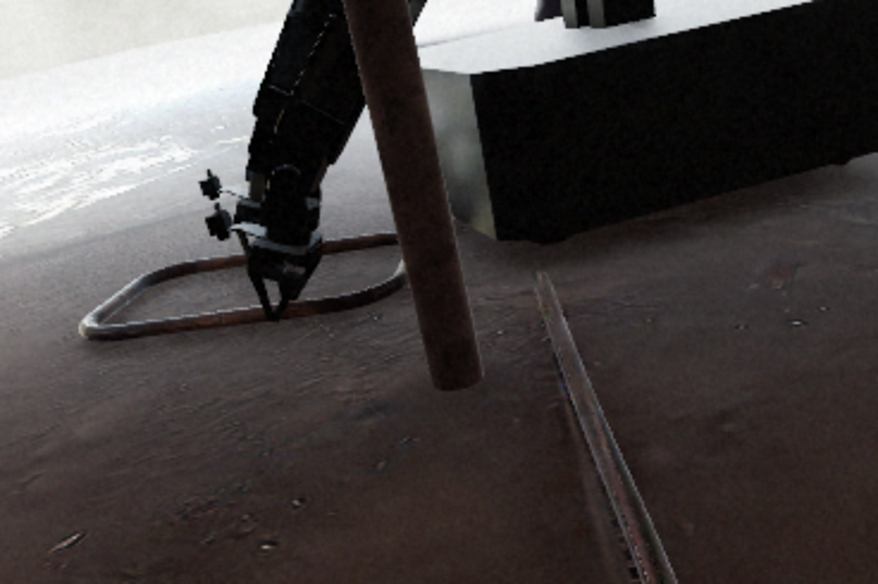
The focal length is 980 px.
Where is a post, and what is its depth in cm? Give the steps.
Location: (433, 272)
Edge pixels: (387, 183), (443, 171)
Size in the image = sqrt((443 - 387)^2 + (183 - 171)^2) = 57 px
True size: about 5.3 cm
Distance = focal length * true size / size in the image = 980 * 5.3 / 57 = 91.1 cm
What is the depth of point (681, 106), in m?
1.22
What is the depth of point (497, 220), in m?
1.26
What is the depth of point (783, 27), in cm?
122.1
